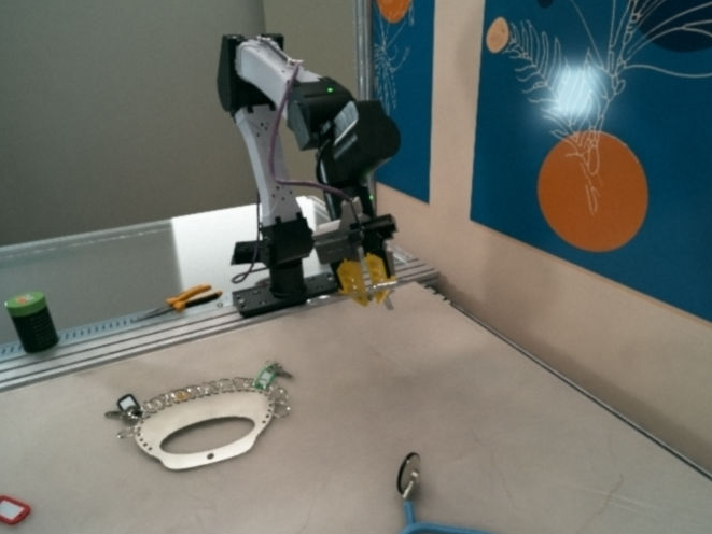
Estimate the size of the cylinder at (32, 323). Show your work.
Actual size: about 9.5 cm
Edges: (22, 294), (42, 351)
Size in the image = sqrt((42 - 22)^2 + (351 - 294)^2) = 60 px
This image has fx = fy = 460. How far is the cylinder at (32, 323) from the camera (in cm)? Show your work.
Depth = focal length * actual size / size in the image = 460 * 9.5 / 60 = 72.8 cm
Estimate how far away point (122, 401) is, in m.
0.619
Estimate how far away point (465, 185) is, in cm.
83.3
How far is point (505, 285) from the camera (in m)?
0.799
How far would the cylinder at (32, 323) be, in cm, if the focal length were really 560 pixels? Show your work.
Depth = focal length * actual size / size in the image = 560 * 9.5 / 60 = 88.7 cm
